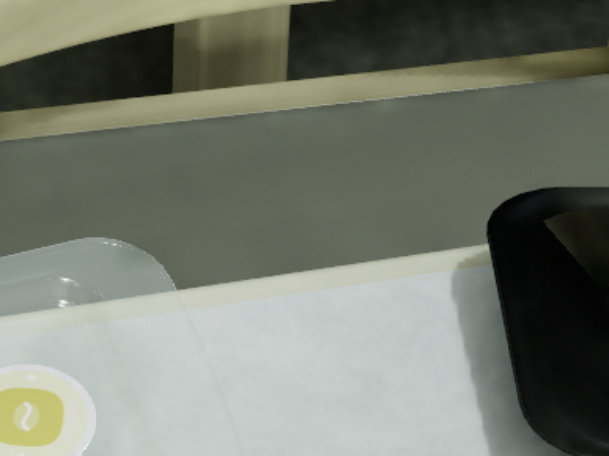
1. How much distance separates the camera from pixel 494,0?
9.8 ft
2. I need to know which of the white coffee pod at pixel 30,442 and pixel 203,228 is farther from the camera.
pixel 203,228
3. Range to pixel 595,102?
7.6 ft
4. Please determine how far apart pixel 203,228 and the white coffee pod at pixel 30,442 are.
1.7 ft
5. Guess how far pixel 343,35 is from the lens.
9.7 ft
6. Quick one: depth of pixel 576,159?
7.5 ft
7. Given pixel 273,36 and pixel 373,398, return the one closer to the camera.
pixel 373,398
